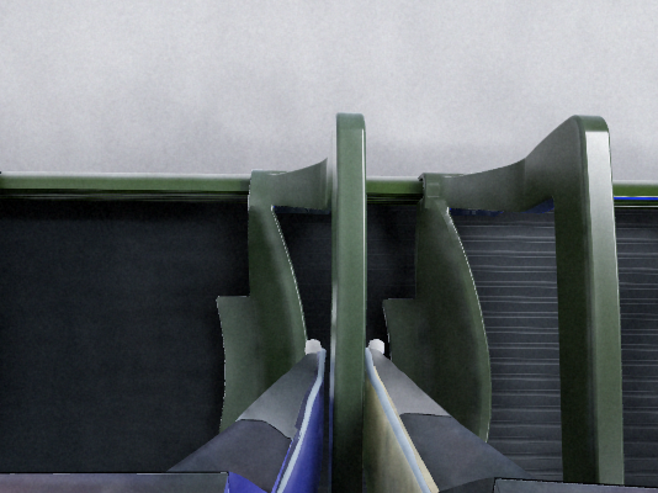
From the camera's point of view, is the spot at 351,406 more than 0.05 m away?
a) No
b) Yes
b)

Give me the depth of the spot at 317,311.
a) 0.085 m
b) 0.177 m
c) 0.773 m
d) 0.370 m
b)

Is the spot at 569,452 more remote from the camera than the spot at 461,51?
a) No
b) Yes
a)

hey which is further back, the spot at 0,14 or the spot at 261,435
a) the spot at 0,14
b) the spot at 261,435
a)

